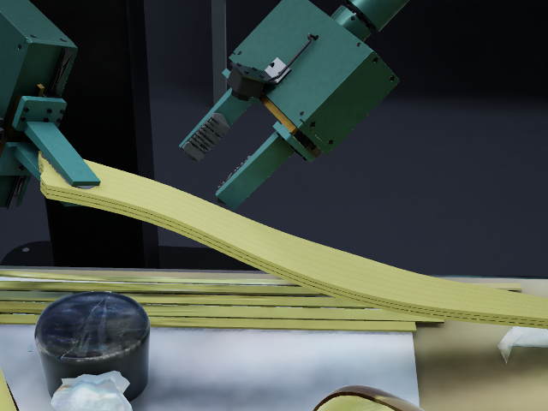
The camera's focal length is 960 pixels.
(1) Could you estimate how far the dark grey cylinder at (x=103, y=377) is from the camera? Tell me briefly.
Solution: The depth is 32.7 inches.
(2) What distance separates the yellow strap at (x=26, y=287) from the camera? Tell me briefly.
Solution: 39.7 inches.
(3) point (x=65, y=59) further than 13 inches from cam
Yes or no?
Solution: Yes
